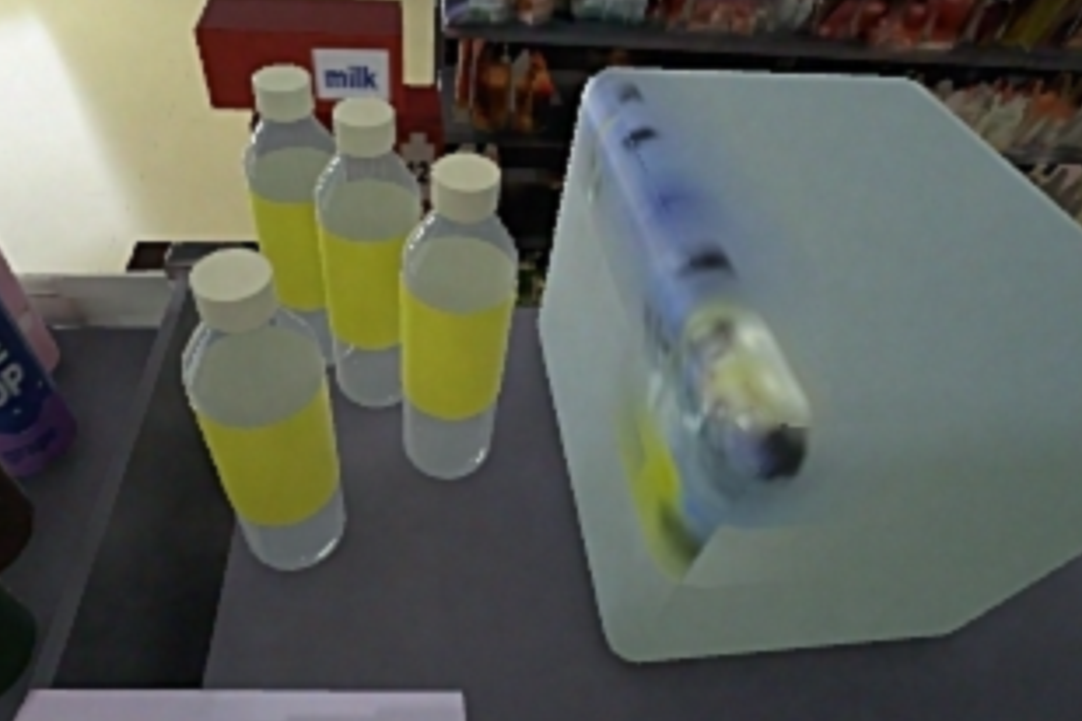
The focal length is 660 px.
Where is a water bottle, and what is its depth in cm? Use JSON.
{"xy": [281, 495], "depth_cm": 37.1}
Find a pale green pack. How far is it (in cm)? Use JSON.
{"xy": [779, 421], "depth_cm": 24.9}
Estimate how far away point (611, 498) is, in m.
0.404
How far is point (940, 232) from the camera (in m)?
0.338
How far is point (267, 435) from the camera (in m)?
0.329
